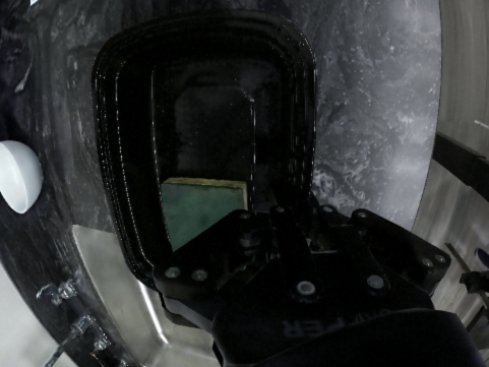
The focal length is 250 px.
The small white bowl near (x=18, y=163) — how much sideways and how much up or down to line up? 32.7 cm left; 0.1 cm up
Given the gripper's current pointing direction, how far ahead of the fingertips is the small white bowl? around 8.6 cm
